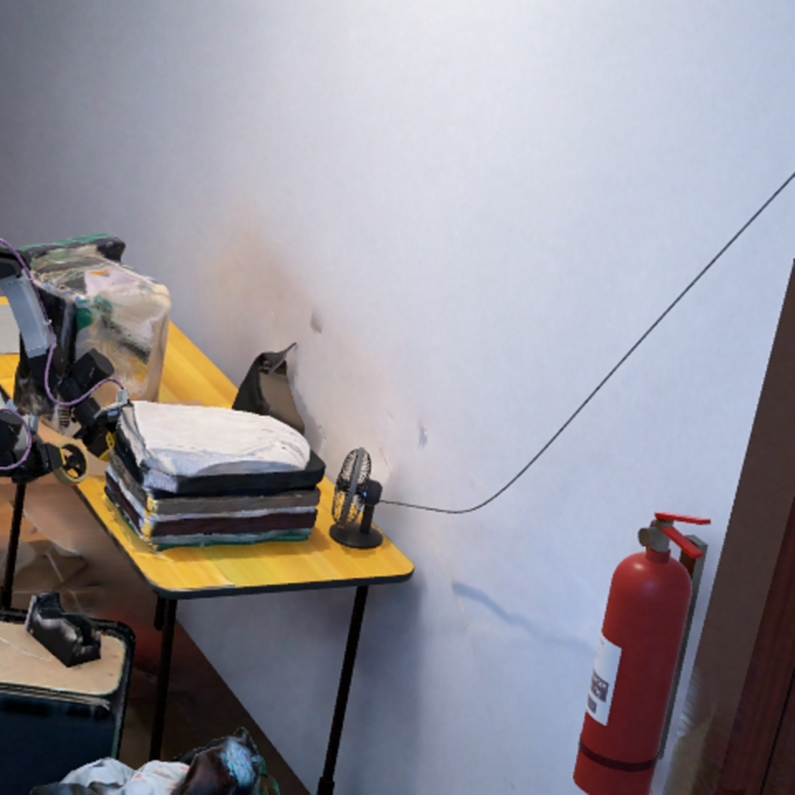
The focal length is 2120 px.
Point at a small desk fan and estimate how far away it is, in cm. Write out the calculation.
Location: (351, 535)
Edge pixels: (355, 449), (355, 548)
Apparent size = 548 - 449 = 99 px
Real size ~ 20.4 cm
Distance = focal length * real size / apparent size = 2120 * 20.4 / 99 = 436.8 cm
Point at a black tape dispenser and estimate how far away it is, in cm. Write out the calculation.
Location: (81, 633)
Edge pixels: (31, 600), (97, 660)
Apparent size = sqrt((97 - 31)**2 + (660 - 600)**2) = 89 px
Real size ~ 17.1 cm
Distance = focal length * real size / apparent size = 2120 * 17.1 / 89 = 407.3 cm
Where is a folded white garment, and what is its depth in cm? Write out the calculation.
Location: (239, 448)
Edge pixels: (125, 435), (309, 451)
Apparent size = sqrt((309 - 125)**2 + (451 - 435)**2) = 185 px
Real size ~ 36.7 cm
Distance = focal length * real size / apparent size = 2120 * 36.7 / 185 = 420.6 cm
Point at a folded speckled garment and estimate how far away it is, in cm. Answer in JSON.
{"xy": [303, 499], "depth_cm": 422.5}
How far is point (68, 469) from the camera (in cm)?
429.9
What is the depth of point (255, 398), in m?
4.607
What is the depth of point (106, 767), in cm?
367.1
